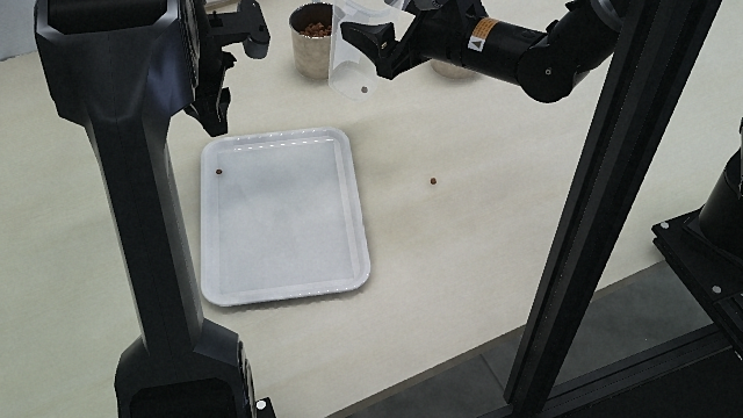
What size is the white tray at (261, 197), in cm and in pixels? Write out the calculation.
True size ≈ 19.4 cm
Edge pixels: (201, 225), (359, 205)
Apparent size = sqrt((359 - 201)^2 + (225 - 205)^2) = 159 px
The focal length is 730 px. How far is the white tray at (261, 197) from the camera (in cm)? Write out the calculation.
Depth = focal length * true size / apparent size = 730 * 19.4 / 159 = 89.1 cm
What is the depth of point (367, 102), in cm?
103.6
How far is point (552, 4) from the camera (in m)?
1.17
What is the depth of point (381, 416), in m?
1.53
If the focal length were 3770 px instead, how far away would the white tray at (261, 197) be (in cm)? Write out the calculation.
Depth = focal length * true size / apparent size = 3770 * 19.4 / 159 = 460.0 cm
